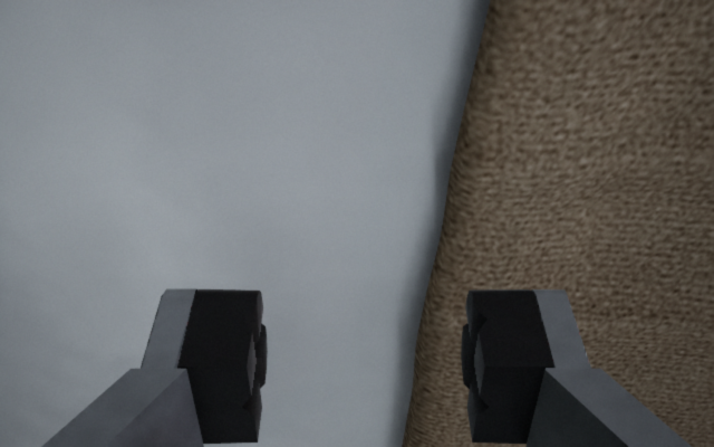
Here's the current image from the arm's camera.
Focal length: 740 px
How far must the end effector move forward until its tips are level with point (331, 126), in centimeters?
8.5 cm
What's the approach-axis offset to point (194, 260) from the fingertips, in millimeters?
86 mm
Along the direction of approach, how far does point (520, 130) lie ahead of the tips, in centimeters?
7.3 cm
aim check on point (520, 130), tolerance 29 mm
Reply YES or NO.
NO
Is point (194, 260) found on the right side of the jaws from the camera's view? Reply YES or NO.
NO
